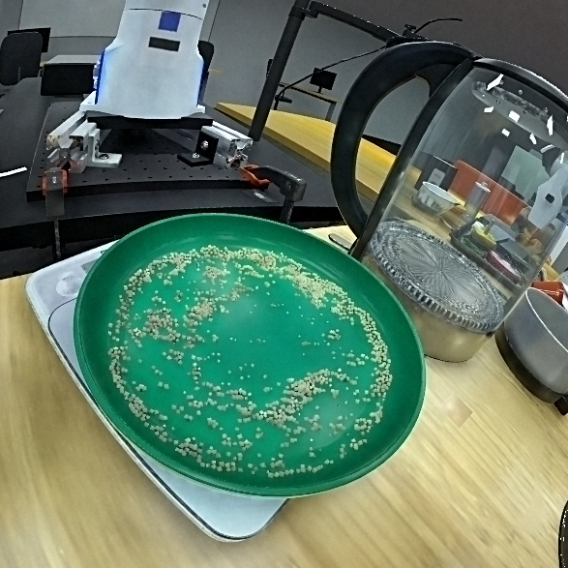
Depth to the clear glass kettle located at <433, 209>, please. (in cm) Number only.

20.0

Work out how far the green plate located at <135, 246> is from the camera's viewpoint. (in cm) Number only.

17.6

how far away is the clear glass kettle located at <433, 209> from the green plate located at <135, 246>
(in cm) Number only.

19.7

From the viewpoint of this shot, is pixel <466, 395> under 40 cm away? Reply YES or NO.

YES

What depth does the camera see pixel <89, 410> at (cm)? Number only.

13.1

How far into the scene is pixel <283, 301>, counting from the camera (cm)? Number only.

19.9

